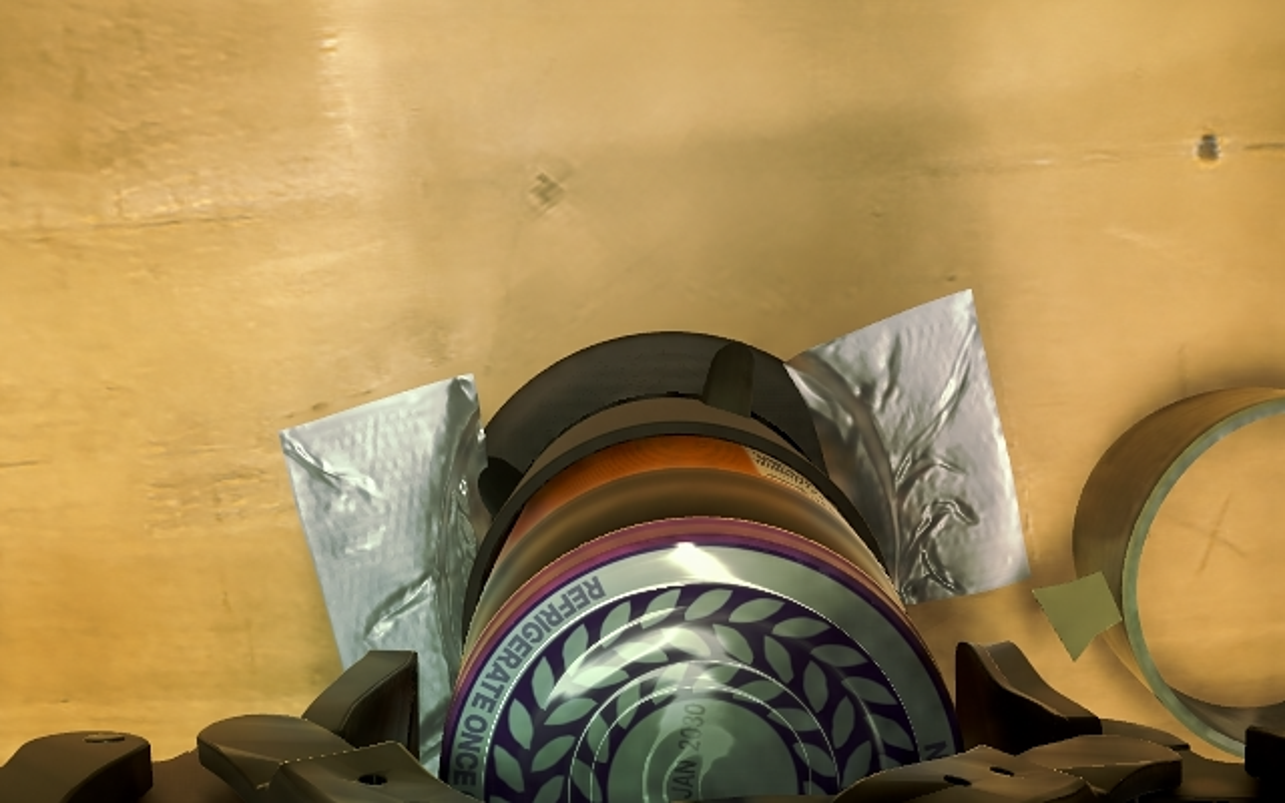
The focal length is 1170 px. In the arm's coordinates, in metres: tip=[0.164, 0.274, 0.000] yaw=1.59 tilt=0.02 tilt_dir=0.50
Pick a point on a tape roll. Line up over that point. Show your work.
Tape roll: at (1099, 581)
Going straight down, the gripper lands at: (670, 568)
Gap right in the picture ≈ 0.092 m
Gap up in the picture ≈ 0.001 m
Picture right, in the arm's axes = (cos(yaw), sin(yaw)) = (cos(1.59), sin(1.59)) = (-0.019, 1.000)
Picture up, in the arm's axes = (-sin(yaw), cos(yaw)) = (-1.000, -0.019)
Move = gap right * picture right + gap up * picture up = 0.092 * (-0.019, 1.000) + 0.001 * (-1.000, -0.019) = (-0.003, 0.092) m
New position = tip + move = (0.164, 0.274) + (-0.003, 0.092) = (0.161, 0.366) m
Distance to move = sqrt((-0.003)^2 + 0.092^2) = 0.092 m
Lined up already (within 0.02 m)? 0.092 >= 0.02, so no
